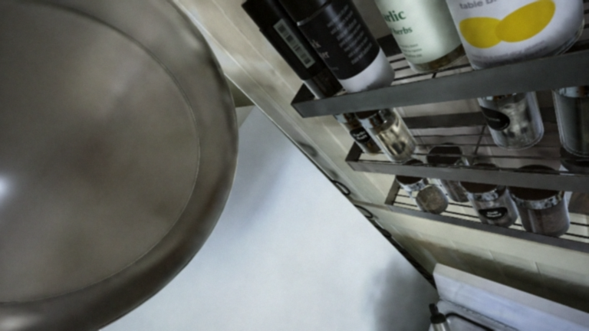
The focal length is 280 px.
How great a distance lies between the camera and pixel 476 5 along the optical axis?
0.160 metres

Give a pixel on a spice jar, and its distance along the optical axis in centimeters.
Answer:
(399, 147), 34.0 centimeters

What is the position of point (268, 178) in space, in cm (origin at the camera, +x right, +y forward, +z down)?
(-4.5, 48.1, 2.2)

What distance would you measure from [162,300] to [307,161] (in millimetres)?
321

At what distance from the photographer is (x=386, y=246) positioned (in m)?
0.751

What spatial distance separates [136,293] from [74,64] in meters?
0.142

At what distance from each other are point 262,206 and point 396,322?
2.075 ft

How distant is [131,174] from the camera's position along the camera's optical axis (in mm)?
166

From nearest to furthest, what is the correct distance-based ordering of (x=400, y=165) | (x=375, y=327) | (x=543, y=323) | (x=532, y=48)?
(x=532, y=48) < (x=400, y=165) < (x=543, y=323) < (x=375, y=327)

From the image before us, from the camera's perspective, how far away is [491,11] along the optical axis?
0.518 feet

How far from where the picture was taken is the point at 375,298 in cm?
73.8

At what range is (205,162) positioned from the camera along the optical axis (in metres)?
0.203

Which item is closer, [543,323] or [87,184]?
[87,184]

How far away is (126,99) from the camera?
15.7cm

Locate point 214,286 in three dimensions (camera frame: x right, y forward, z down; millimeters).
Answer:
(-124, 435, 188)

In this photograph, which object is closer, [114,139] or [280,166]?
[114,139]

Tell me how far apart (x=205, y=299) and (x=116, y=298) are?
27.9cm

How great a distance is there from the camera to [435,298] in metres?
0.992
